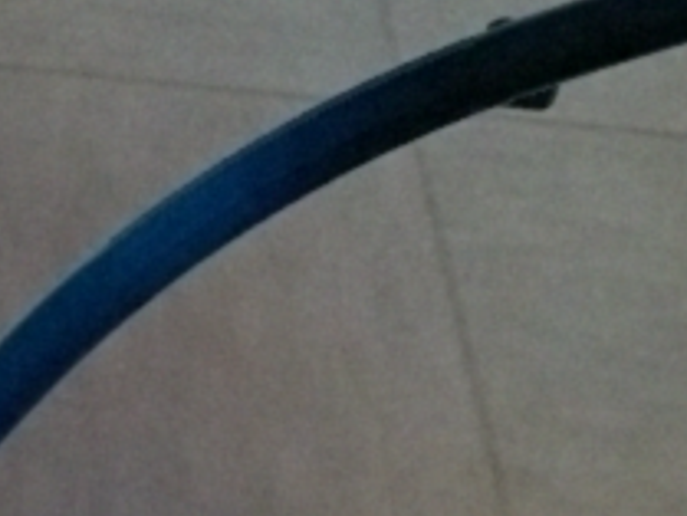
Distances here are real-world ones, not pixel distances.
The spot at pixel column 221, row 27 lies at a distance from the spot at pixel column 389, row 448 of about 0.2 m.
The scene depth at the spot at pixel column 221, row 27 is 1.5 m.
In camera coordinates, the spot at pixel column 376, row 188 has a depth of 1.4 m.
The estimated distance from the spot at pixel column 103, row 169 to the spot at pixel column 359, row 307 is 0.1 m.
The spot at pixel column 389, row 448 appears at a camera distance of 1.3 m.
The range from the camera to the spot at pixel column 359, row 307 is 1.4 m.
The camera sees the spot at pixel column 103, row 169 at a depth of 1.4 m.
